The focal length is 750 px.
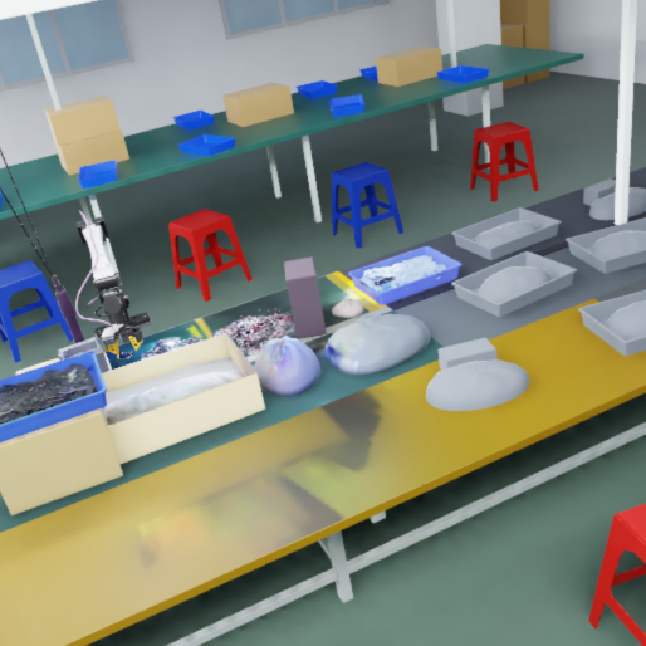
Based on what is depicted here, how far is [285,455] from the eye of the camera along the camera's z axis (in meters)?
2.00

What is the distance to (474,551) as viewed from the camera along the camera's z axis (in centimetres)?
259.2

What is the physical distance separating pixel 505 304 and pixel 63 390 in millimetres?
1388

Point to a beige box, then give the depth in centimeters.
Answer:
[16,470], 190.2 centimeters

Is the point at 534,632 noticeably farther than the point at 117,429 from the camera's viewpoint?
Yes

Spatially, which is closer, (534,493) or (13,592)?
(13,592)

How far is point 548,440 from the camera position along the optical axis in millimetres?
3051

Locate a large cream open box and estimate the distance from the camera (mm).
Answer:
(186, 425), 2119 mm

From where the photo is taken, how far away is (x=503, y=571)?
2497 mm

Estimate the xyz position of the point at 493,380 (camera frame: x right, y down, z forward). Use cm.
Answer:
(46.5, 15.7, 206.9)

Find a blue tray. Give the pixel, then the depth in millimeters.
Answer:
(385, 298), 2664 millimeters

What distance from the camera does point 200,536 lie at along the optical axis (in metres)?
1.77

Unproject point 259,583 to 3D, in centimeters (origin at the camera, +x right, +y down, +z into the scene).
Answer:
(-22.0, 90.5, 260.1)

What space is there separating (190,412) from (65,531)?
45.2 cm

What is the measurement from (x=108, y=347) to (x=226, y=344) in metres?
0.42

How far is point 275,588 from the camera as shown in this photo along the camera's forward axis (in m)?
2.57

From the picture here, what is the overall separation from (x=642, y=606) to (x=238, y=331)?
156.4 centimetres

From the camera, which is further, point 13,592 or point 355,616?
point 355,616

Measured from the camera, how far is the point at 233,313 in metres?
2.80

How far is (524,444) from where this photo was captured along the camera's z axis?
75.64 inches
